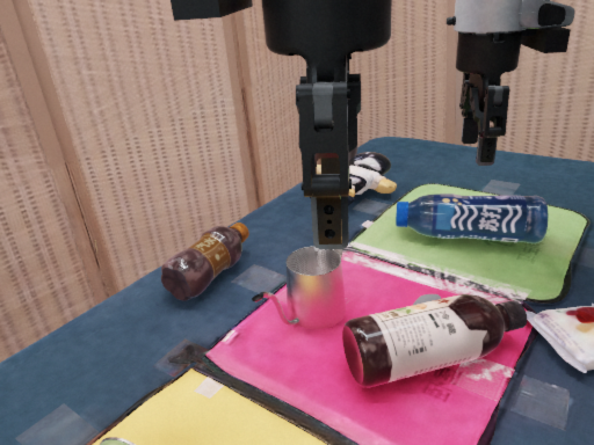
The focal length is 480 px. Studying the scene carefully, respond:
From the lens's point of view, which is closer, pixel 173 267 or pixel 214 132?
pixel 173 267

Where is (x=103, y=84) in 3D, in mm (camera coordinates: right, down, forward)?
(-413, -296, 1026)

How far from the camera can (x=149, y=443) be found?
44.3 cm

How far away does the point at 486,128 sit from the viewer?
582 millimetres

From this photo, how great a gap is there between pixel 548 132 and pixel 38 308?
52.78 inches

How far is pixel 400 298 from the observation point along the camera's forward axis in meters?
0.611

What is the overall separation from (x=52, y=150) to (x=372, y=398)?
834 mm

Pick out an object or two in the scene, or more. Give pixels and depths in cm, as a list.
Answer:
- soda bottle [208,257]: 64.2 cm
- dark juice bottle [450,322]: 46.9 cm
- steel pitcher [309,283]: 54.0 cm
- blue drink bottle [425,218]: 70.8 cm

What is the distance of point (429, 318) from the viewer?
471 millimetres

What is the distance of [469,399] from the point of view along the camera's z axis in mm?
462

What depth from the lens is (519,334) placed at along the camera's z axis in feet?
1.765

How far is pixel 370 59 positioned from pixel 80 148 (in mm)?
956

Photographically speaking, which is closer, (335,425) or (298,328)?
(335,425)

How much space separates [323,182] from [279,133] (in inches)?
50.51

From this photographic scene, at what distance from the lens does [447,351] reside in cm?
46.4

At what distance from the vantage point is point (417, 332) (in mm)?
461

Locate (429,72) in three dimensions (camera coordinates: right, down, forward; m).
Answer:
(0.402, -0.455, 1.453)

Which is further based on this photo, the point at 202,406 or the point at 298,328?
the point at 298,328
